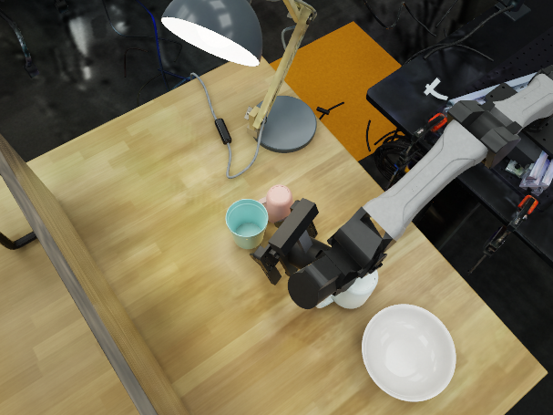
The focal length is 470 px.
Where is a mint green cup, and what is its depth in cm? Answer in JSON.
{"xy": [248, 230], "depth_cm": 89.8}
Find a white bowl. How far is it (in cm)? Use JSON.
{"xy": [394, 352], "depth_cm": 81.2}
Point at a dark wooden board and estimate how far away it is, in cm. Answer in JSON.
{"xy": [105, 305], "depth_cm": 62.7}
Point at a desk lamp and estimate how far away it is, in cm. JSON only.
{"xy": [292, 127], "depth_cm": 99.6}
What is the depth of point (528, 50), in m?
1.131
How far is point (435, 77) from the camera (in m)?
1.092
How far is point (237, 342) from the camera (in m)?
0.810
